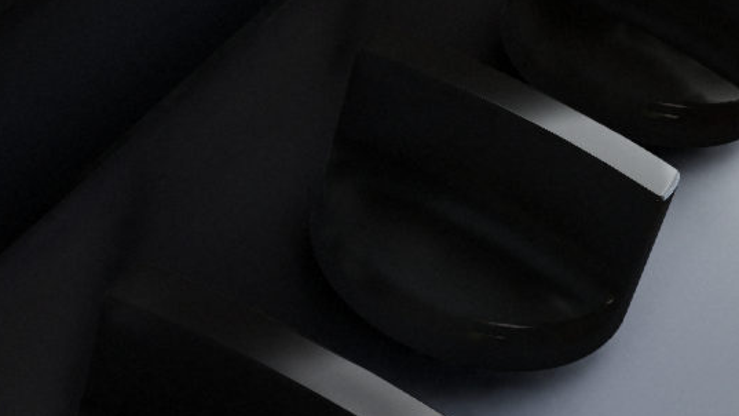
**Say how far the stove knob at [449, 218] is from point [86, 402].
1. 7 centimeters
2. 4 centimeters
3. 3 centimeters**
1

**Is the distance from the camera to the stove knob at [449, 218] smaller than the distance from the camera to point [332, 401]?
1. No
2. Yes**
1

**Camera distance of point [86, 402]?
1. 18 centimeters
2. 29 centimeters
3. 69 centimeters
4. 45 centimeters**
2

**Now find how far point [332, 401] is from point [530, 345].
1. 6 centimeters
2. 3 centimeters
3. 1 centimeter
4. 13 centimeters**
1

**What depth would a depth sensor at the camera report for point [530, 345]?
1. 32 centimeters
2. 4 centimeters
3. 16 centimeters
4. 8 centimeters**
1

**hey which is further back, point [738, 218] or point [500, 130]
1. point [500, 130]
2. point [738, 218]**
2

